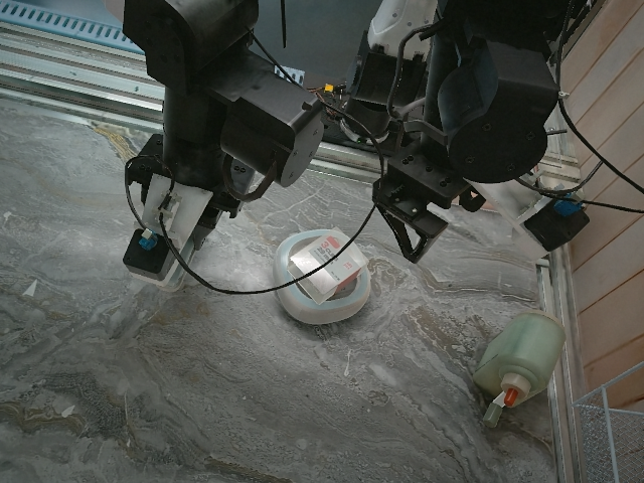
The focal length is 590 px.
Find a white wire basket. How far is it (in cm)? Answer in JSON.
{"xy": [607, 417], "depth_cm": 44.0}
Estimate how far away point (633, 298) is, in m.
0.666
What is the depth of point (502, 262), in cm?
72.2
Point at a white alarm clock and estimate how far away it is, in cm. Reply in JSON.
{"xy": [349, 304], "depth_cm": 61.0}
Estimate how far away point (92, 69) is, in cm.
75.5
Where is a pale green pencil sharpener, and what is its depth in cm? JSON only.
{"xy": [526, 368], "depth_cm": 55.9}
